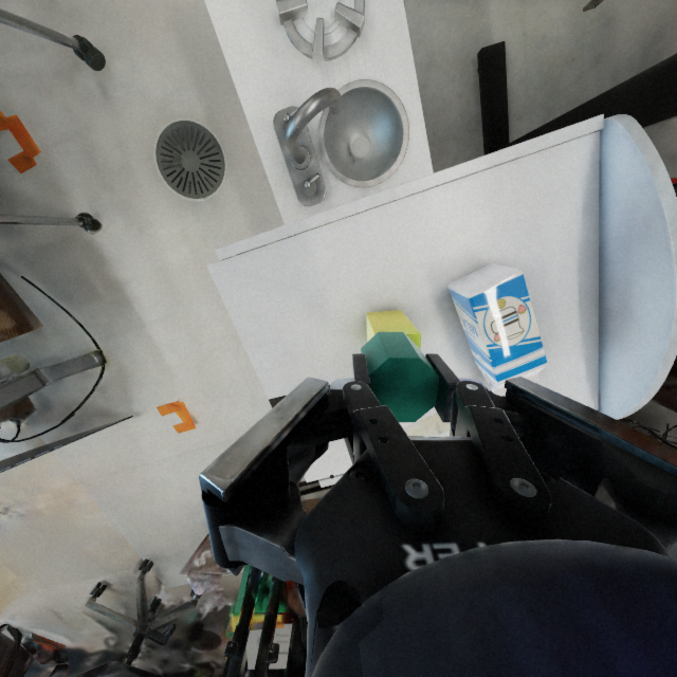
### For this photo, is the blue white box located at (488, 312) or the grey sink bowl located at (360, 147) closer to the camera?
Should be the blue white box.

### I want to know how far pixel (44, 467) is from the grey sink bowl located at (360, 147). Give it in metres.
I get 1.896 m.

### Is pixel (36, 285) nearer the camera than pixel (44, 467), or is it the reverse?
Pixel (36, 285).

### Can you tell how far pixel (61, 425) is from the camera? Give it in metres.
Pixel (61, 425) sits about 1.260 m away.

### which is nearer, pixel (365, 290) or pixel (476, 389)
Pixel (476, 389) is in front.

### Between the blue white box located at (488, 312) and pixel (266, 363), what's the distance? Give it in metres.
Best guess: 0.183 m.

